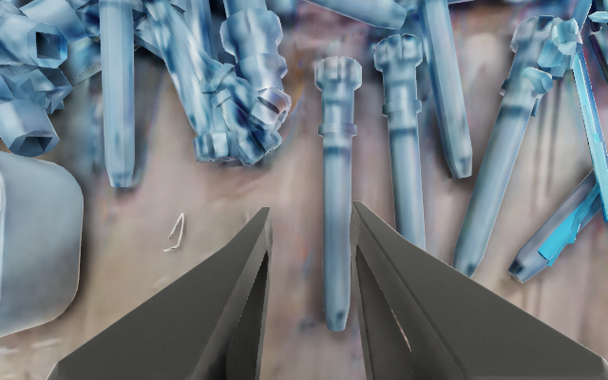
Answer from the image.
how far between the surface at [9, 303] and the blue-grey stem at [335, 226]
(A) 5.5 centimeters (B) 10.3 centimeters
(B) 10.3 centimeters
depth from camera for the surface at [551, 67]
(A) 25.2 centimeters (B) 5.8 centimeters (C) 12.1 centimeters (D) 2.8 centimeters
(C) 12.1 centimeters
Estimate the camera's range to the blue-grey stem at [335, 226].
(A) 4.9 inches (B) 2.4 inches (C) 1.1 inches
(A) 4.9 inches
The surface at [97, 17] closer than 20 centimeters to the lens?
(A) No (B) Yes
(B) Yes
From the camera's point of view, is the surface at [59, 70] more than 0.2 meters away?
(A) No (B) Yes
(A) No
